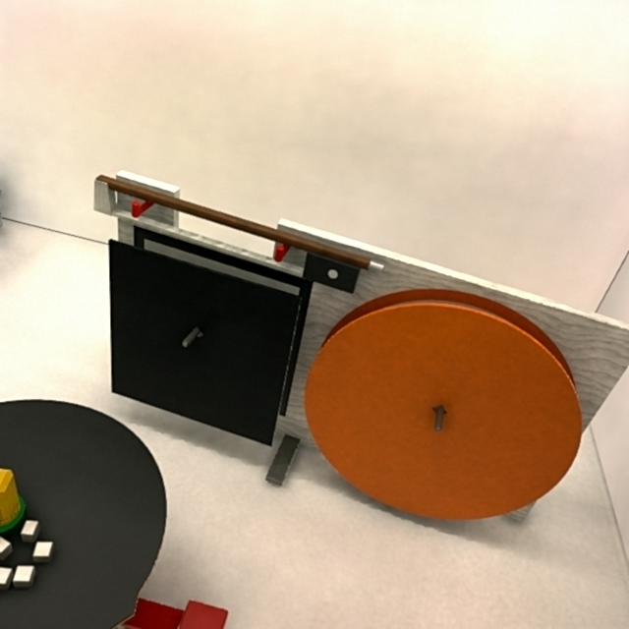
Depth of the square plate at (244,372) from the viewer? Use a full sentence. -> The estimated depth of the square plate at (244,372) from the camera is 42cm.
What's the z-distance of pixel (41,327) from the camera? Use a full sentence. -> The depth of pixel (41,327) is 56cm.
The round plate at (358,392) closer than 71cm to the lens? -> Yes
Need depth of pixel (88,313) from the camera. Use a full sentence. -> Along the camera's viewing axis, pixel (88,313) is 59cm out.
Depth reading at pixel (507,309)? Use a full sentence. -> In camera coordinates, pixel (507,309) has a depth of 37cm.
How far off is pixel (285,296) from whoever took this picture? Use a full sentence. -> The estimated depth of pixel (285,296) from the camera is 38cm.
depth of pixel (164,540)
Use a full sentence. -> Measured from the camera, pixel (164,540) is 41cm away.
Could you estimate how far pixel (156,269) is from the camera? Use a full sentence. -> Pixel (156,269) has a depth from the camera of 40cm.
